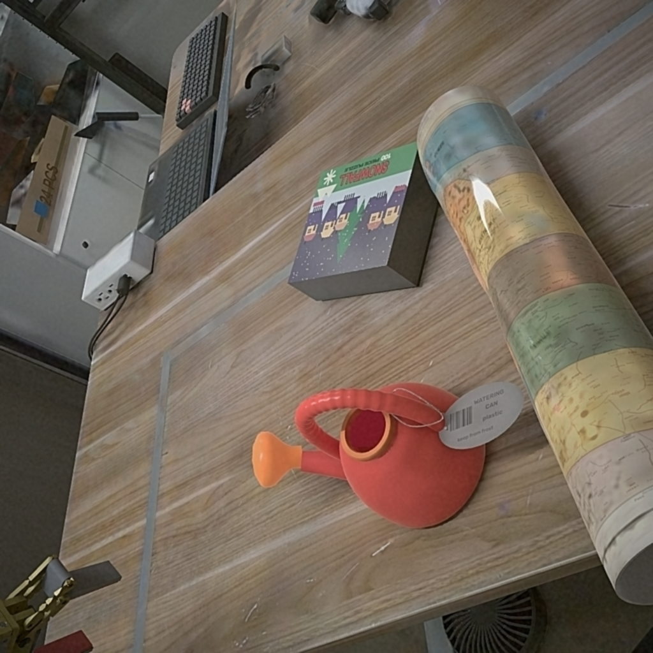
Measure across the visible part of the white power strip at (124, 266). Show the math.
Physical size ~ 15.6 cm
Edges: (85, 301), (154, 240)
Size in pixels = sqrt((154 - 85)**2 + (301 - 240)**2) = 92 px
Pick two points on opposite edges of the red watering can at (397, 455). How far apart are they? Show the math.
Physical size ~ 20.5 cm
Edges: (252, 457), (485, 454)
Size in pixels = sqrt((485 - 252)**2 + (457 - 454)**2) = 233 px
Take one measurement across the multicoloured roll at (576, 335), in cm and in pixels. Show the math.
Physical size ~ 9.1 cm
Edges: (515, 363), (635, 309)
Size in pixels = sqrt((635 - 515)**2 + (363 - 309)**2) = 132 px
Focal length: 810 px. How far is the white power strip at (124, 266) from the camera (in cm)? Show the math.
Depth = focal length * physical size / size in pixels = 810 * 15.6 / 92 = 137.3 cm
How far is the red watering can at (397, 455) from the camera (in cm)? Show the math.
Depth = focal length * physical size / size in pixels = 810 * 20.5 / 233 = 71.3 cm
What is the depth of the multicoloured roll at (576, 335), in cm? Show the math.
Depth = focal length * physical size / size in pixels = 810 * 9.1 / 132 = 55.8 cm
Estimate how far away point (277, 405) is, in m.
0.918
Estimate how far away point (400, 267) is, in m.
0.811
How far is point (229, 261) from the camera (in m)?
1.143
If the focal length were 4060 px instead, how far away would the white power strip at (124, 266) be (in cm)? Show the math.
Depth = focal length * physical size / size in pixels = 4060 * 15.6 / 92 = 688.4 cm
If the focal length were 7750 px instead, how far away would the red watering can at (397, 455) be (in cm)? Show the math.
Depth = focal length * physical size / size in pixels = 7750 * 20.5 / 233 = 681.9 cm
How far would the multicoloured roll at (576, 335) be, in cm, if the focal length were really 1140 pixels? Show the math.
Depth = focal length * physical size / size in pixels = 1140 * 9.1 / 132 = 78.6 cm
